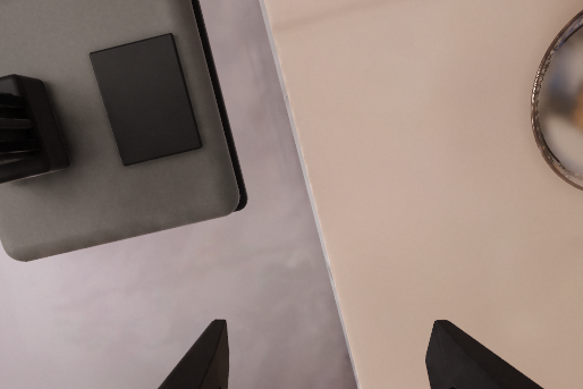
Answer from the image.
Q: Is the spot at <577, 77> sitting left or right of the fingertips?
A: right
